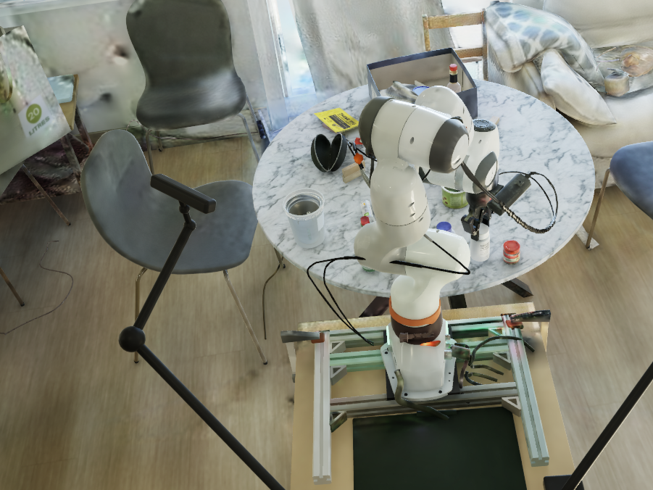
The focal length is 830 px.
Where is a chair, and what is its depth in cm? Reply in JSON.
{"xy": [179, 18], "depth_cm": 356.8}
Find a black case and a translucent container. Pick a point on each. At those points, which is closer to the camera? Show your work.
Black case: pixel (335, 151), depth ≈ 266.0 cm
Translucent container: pixel (303, 226), depth ≈ 227.3 cm
Depths: 227.3 < 266.0
Answer: translucent container
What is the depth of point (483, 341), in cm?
199.6
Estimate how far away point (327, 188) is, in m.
2.532
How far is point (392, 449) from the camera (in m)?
1.855
